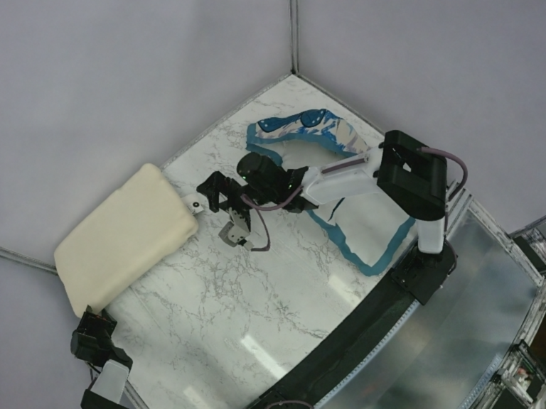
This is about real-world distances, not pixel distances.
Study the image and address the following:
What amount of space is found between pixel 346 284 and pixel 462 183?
0.420m

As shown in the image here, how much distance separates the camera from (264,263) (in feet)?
2.301

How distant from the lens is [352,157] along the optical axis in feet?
1.349

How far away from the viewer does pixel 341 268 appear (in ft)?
2.229

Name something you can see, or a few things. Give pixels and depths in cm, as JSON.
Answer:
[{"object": "cream pillow", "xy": [121, 251], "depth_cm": 66.1}]

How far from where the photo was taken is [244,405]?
55.9 centimetres

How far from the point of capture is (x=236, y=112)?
3.024 ft

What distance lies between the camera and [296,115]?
81.2 cm

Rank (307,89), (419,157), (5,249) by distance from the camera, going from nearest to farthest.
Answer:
(419,157) < (5,249) < (307,89)

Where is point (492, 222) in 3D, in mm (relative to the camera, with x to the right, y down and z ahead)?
(714, 59, 677)

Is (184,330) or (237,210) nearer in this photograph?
(237,210)

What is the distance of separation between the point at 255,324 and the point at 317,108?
71.0cm

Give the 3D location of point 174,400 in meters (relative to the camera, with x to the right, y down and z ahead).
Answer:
(-0.268, 0.535, 0.567)

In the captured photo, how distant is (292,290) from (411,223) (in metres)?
0.377

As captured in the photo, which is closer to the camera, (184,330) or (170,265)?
(184,330)

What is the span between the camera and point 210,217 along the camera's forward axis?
763 mm

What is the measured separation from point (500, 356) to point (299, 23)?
126.7 centimetres

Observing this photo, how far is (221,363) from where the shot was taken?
60.7 cm
